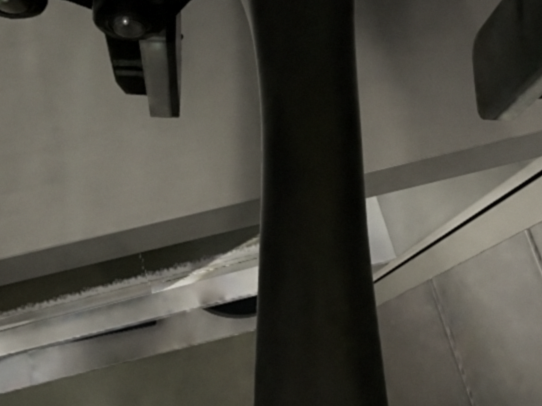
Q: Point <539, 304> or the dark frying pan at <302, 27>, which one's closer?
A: the dark frying pan at <302, 27>
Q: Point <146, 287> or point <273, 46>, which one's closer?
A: point <273, 46>
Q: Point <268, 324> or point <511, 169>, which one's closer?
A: point <268, 324>
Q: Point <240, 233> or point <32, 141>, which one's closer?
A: point <32, 141>
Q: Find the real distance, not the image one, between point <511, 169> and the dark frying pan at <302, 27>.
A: approximately 12.1in
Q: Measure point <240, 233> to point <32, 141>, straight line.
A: approximately 10.5in
